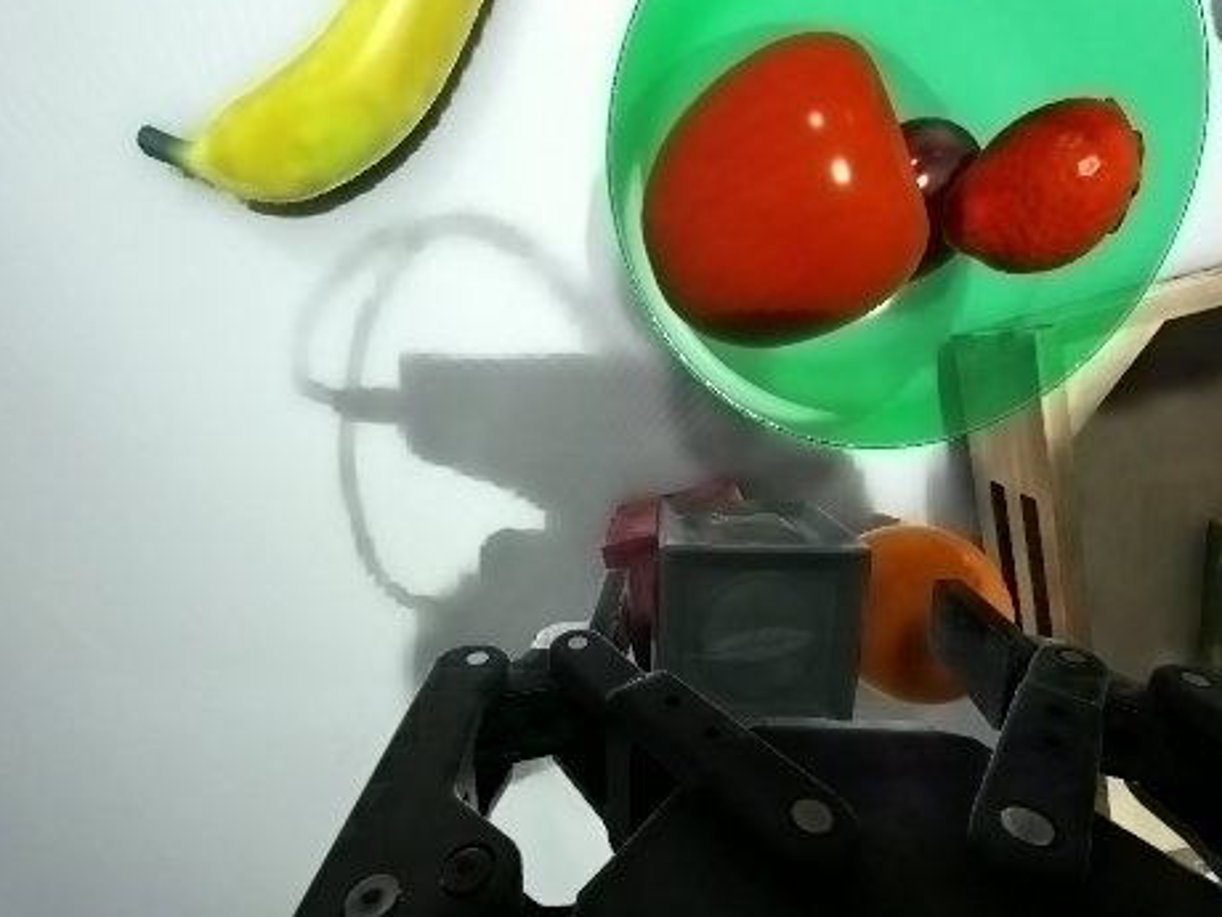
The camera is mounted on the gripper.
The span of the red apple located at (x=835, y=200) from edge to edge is 0.077m.
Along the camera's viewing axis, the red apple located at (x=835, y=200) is 0.120m out.
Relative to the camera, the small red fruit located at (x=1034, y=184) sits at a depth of 0.140m.
